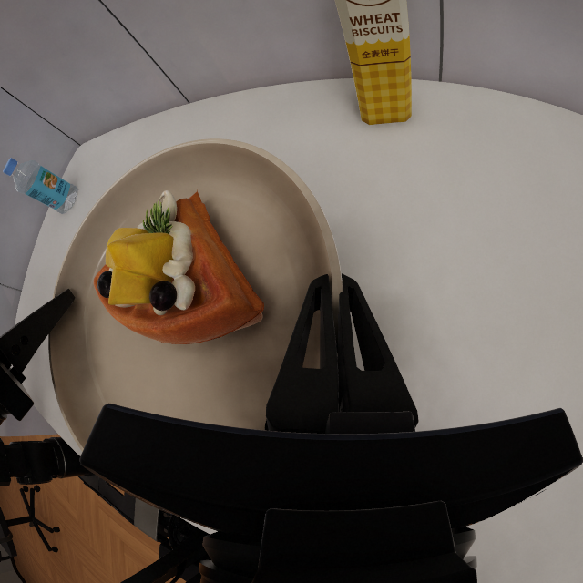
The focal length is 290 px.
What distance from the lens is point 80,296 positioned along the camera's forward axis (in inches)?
7.25

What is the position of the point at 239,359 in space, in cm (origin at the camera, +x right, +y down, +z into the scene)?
(-2.7, 3.5, 14.4)

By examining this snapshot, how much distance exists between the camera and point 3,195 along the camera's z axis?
393 mm

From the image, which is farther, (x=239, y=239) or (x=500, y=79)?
(x=500, y=79)

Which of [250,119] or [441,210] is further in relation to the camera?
[250,119]

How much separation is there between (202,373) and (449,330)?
18.7 centimetres

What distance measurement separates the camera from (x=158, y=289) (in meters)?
0.108

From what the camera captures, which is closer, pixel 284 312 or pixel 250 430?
pixel 250 430

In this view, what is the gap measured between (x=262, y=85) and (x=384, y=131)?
0.712ft

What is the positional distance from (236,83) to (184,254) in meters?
0.388

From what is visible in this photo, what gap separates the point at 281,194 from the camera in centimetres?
14.8

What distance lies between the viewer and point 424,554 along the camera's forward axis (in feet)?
0.068

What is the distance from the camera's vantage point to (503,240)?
0.209 meters

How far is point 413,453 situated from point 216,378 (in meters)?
0.121

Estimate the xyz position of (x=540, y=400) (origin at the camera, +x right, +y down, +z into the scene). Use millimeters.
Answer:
(209, 91, 167)

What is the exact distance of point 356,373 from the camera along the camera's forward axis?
7.2cm

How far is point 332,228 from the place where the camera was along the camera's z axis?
263 millimetres
